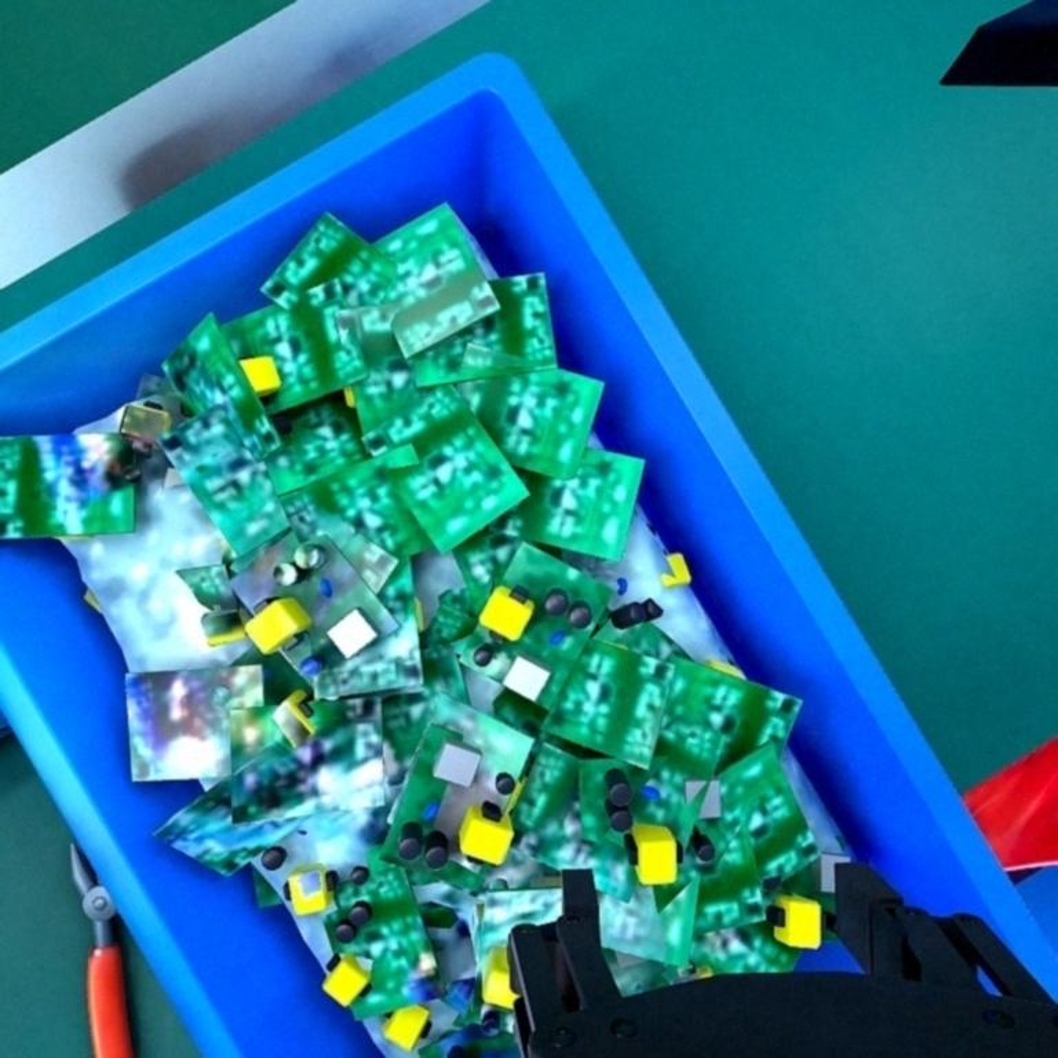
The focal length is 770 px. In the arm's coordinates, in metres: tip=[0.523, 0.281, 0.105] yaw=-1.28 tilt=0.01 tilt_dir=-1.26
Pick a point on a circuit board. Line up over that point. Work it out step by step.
Circuit board: pixel (604, 801)
Spot straight below the gripper: (666, 812)
Error right in the picture ≈ -0.021 m
Error up in the picture ≈ 0.003 m
Picture right, in the arm's axes = (cos(yaw), sin(yaw)) = (cos(-1.28), sin(-1.28)) = (0.287, -0.958)
Picture up, in the arm's axes = (-sin(yaw), cos(yaw)) = (0.958, 0.287)
Move = error right × picture right + error up × picture up = -0.021 × (0.287, -0.958) + 0.003 × (0.958, 0.287) = (-0.003, 0.021) m
New position = tip + move = (0.523, 0.281) + (-0.003, 0.021) = (0.520, 0.302) m
Length of the move = √((-0.003)² + 0.021²) = 0.021 m
Lined up to begin with (within 0.02 m)? 0.021 ≥ 0.02, so no
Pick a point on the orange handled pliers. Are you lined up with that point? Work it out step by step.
Orange handled pliers: pixel (108, 989)
Spot straight below the gripper: (666, 812)
Error right in the picture ≈ -0.217 m
Error up in the picture ≈ -0.084 m
Picture right, in the arm's axes = (cos(yaw), sin(yaw)) = (cos(-1.28), sin(-1.28)) = (0.287, -0.958)
Picture up, in the arm's axes = (-sin(yaw), cos(yaw)) = (0.958, 0.287)
Move = error right × picture right + error up × picture up = -0.217 × (0.287, -0.958) + (-0.084) × (0.958, 0.287) = (-0.143, 0.184) m
New position = tip + move = (0.523, 0.281) + (-0.143, 0.184) = (0.380, 0.465) m
Length of the move = √((-0.143)² + 0.184²) = 0.233 m
Lined up (within 0.02 m)? 0.233 ≥ 0.02, so no
